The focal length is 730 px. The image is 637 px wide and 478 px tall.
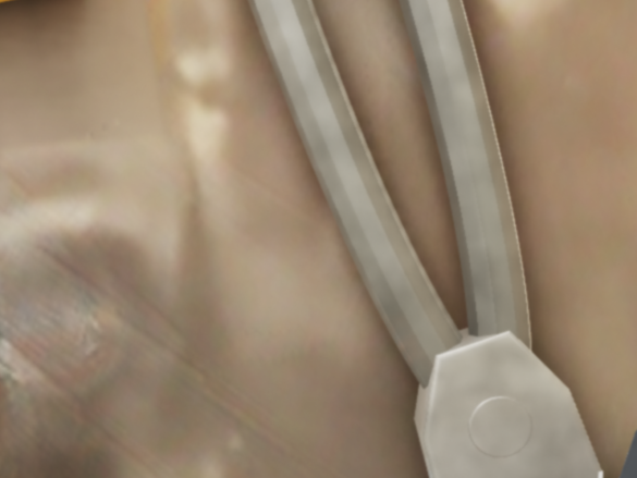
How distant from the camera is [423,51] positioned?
0.111 metres

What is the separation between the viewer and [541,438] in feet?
0.373

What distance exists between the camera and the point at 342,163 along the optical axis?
0.363ft

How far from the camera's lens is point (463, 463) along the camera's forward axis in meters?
0.114

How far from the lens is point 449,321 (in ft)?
0.378

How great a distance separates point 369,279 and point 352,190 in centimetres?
1.4

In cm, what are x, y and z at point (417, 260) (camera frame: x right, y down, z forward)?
(1.6, 0.3, 11.5)

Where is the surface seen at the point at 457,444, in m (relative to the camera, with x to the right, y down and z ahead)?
(0.022, 0.032, 0.114)

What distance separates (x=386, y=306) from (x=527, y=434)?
0.097 feet

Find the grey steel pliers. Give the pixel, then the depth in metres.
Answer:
(499, 430), 0.113 metres

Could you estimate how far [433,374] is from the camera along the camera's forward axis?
113 millimetres

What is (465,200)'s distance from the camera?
11.2cm

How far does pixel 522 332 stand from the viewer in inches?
4.48

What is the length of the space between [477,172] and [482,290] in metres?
0.018
